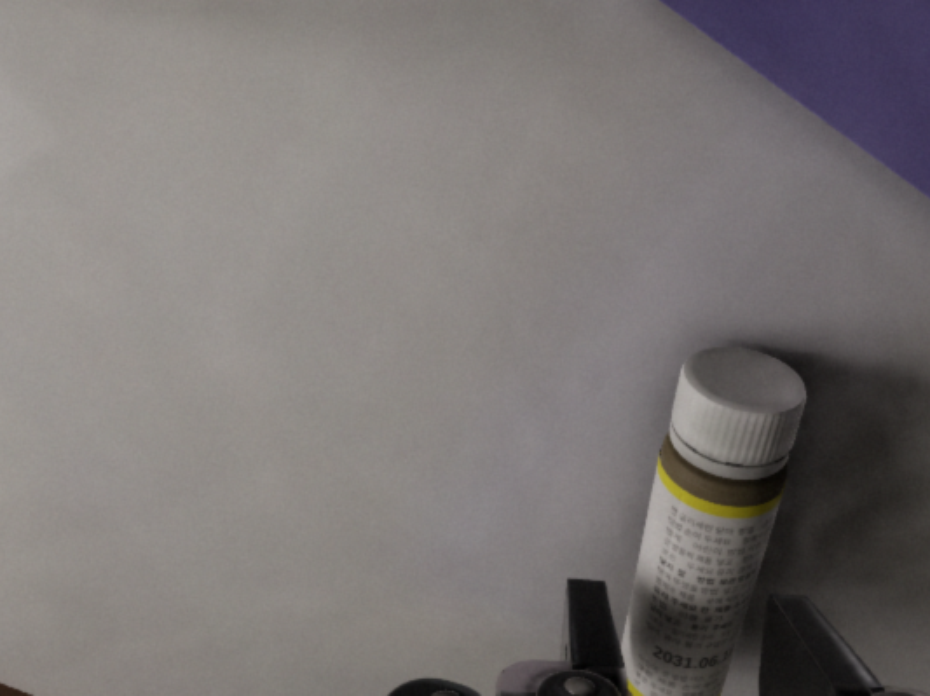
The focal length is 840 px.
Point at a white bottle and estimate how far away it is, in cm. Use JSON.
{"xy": [676, 559], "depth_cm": 14.9}
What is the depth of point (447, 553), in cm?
17.8
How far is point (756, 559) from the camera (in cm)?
14.9
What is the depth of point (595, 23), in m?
0.122
